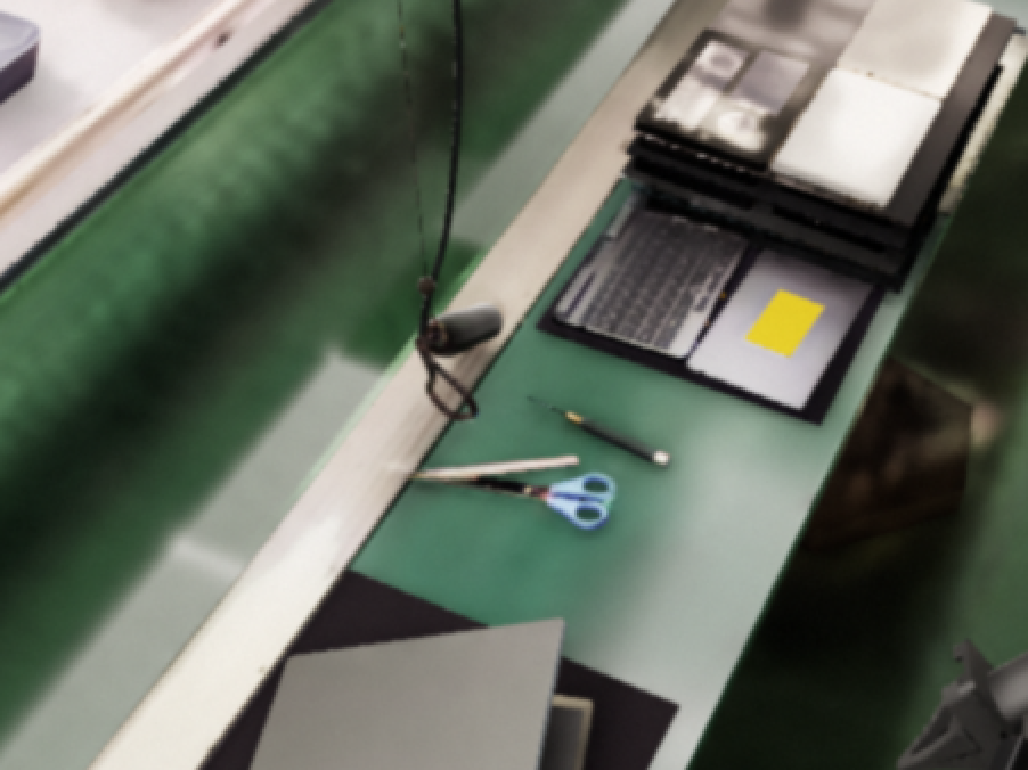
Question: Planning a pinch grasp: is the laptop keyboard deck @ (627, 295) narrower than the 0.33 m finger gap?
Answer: yep

